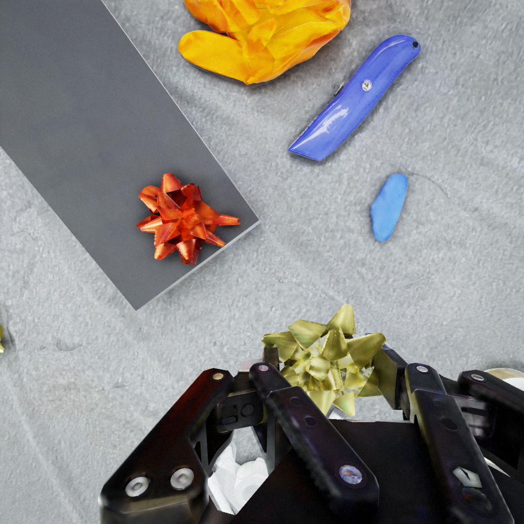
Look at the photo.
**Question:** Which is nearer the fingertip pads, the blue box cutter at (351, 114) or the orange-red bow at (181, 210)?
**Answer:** the orange-red bow

